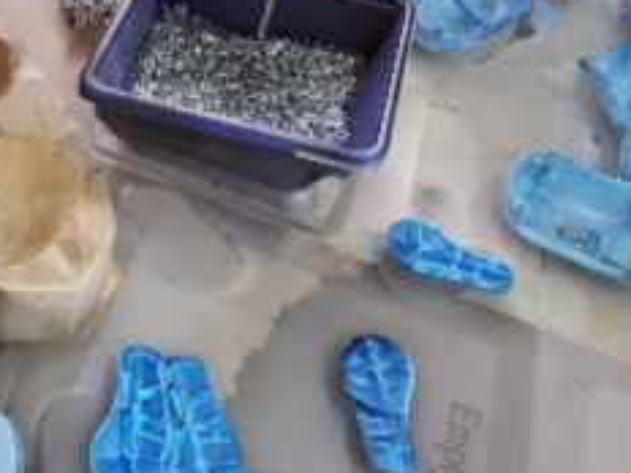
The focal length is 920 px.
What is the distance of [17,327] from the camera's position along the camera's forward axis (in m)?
0.42

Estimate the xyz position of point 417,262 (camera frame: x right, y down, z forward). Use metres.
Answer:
(0.056, 0.014, 0.531)

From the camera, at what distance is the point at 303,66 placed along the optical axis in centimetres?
55.5

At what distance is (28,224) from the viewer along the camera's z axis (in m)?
0.45

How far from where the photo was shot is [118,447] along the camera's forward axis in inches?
16.23

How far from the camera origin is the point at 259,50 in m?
0.56

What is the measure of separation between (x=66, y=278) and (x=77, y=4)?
22.9 centimetres

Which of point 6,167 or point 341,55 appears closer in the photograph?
point 6,167

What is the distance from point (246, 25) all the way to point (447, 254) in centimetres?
18.8

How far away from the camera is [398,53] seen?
520 millimetres

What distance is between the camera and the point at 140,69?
1.771 feet

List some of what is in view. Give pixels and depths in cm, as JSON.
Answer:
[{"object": "dark blue screw box", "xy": [292, 161], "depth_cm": 48.2}]

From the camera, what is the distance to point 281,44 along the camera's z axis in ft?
1.87

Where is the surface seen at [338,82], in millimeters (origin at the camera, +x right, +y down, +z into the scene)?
(13, -92, 552)

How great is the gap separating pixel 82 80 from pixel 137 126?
4.0cm

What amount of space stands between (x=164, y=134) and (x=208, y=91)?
64 millimetres

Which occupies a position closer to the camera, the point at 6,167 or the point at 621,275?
the point at 6,167

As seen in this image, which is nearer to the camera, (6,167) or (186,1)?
(6,167)
